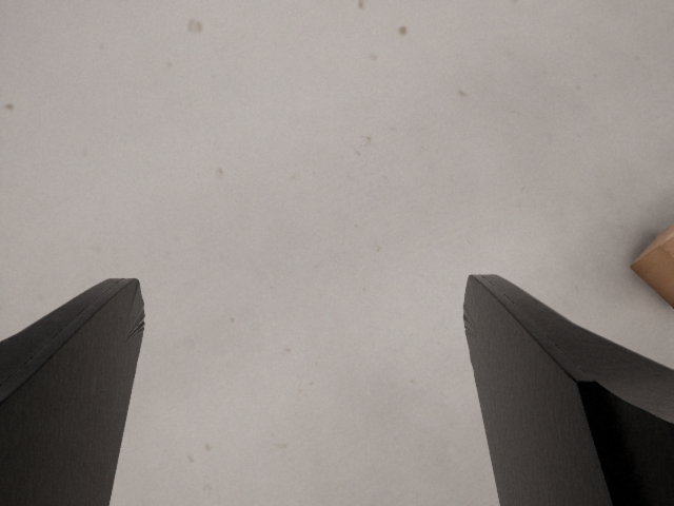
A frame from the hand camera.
Would you say point (575, 177) or point (277, 492) is farther from the camera?
Answer: Point (575, 177)
Depth ordering question: point (250, 208) in front of point (33, 362) relative to the camera? (yes/no)
Answer: No
What is the distance between the camera and point (211, 89) (inches)?
Answer: About 15.0 inches
how far away is point (190, 293) from the camera in this shot
Measure in inches.
Answer: About 13.4 inches
Estimate the distance from the camera to point (293, 136). Measure in inches.
Answer: About 14.9 inches
